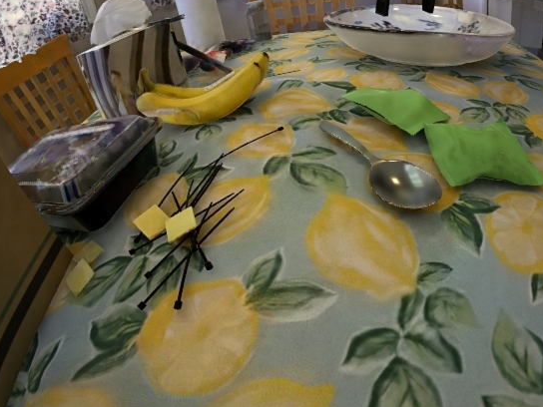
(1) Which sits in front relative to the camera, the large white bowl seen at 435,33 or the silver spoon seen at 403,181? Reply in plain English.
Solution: I'd say the silver spoon.
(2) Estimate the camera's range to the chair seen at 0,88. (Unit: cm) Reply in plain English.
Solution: It's roughly 68.6 cm from the lens.
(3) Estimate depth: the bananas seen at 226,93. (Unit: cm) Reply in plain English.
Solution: It's 35.3 cm away.
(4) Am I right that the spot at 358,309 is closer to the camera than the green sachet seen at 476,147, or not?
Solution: yep
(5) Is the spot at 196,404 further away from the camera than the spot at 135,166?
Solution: nope
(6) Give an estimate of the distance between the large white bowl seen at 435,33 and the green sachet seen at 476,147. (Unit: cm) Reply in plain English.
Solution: Close to 20.4 cm.
